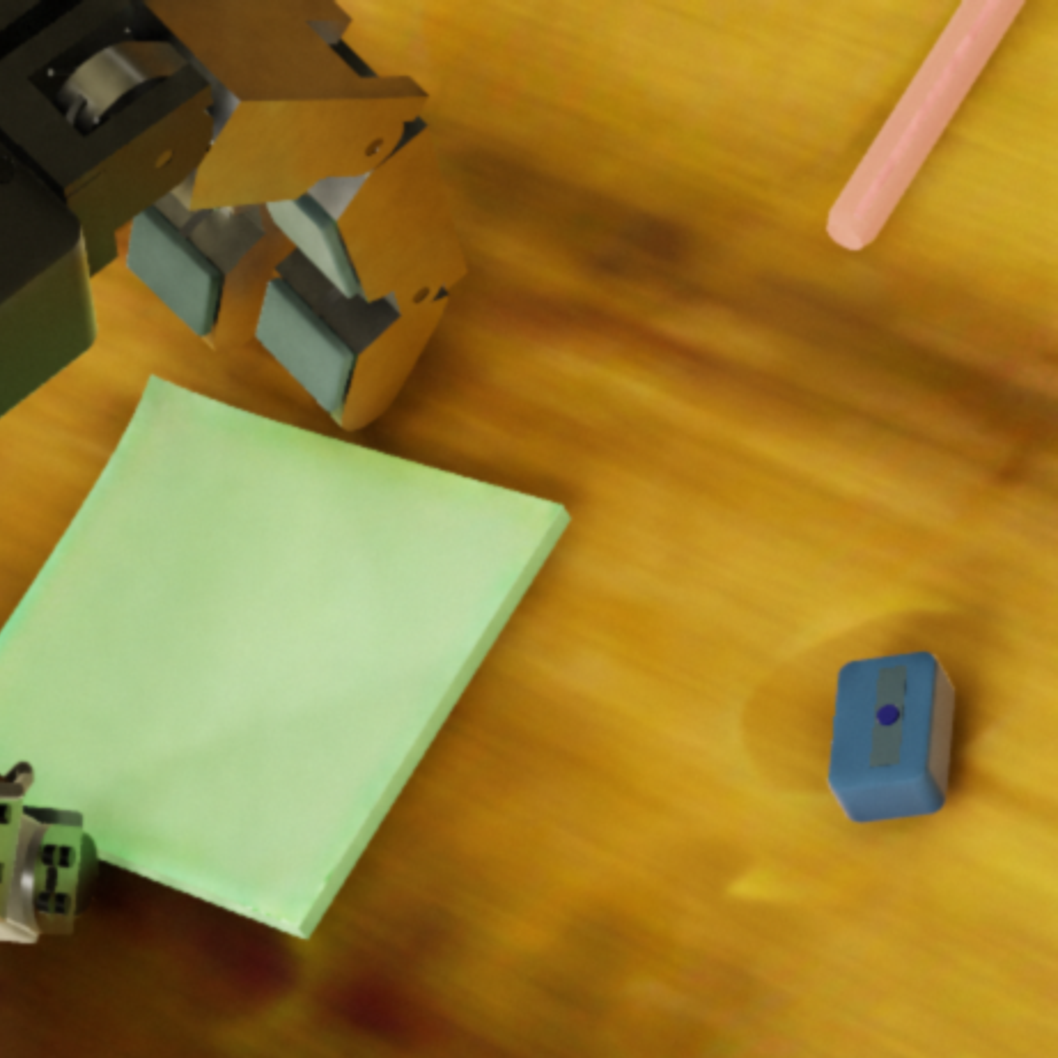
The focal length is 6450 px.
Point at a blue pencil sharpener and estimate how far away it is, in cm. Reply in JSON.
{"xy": [870, 747], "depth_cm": 108.1}
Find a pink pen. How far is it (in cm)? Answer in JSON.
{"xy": [912, 115], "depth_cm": 116.3}
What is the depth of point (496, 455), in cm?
117.0
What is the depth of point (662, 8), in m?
1.219
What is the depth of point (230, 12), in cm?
108.8
